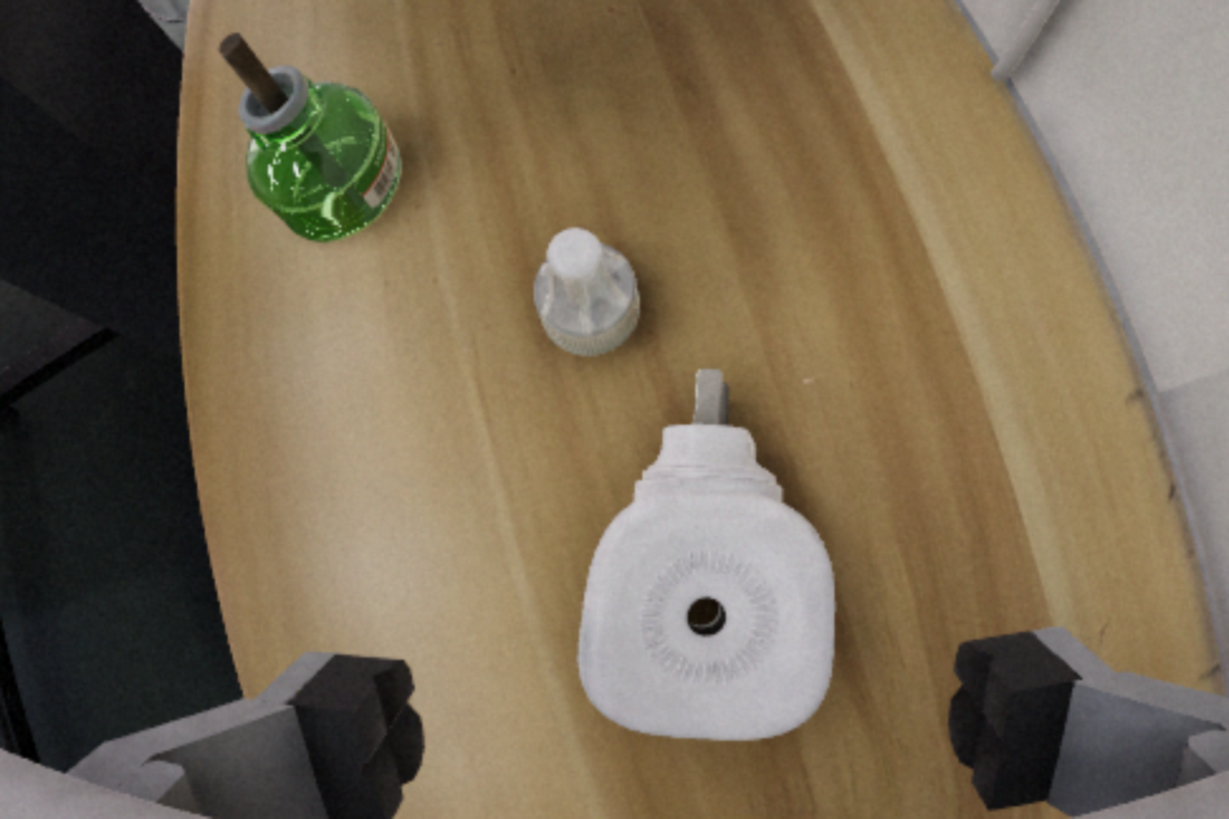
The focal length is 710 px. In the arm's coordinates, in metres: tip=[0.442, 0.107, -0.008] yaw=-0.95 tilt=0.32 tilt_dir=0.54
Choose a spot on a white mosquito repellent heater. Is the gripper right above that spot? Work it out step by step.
White mosquito repellent heater: pixel (767, 673)
Where the gripper would land: (679, 641)
Gap right in the picture ~ 0.018 m
Gap up in the picture ~ -0.008 m
Picture right, in the arm's axes = (cos(yaw), sin(yaw)) = (cos(-0.95), sin(-0.95)) = (0.582, -0.813)
Picture up, in the arm's axes = (-sin(yaw), cos(yaw)) = (0.813, 0.582)
Move = gap right * picture right + gap up * picture up = 0.018 * (0.582, -0.813) + (-0.008) * (0.813, 0.582) = (0.004, -0.019) m
Goal = tip + move = (0.442, 0.107) + (0.004, -0.019) = (0.446, 0.088) m
Length of the move = sqrt(0.004**2 + (-0.019)**2) = 0.019 m
Lined up (within 0.02 m)? 0.019 < 0.02, so yes
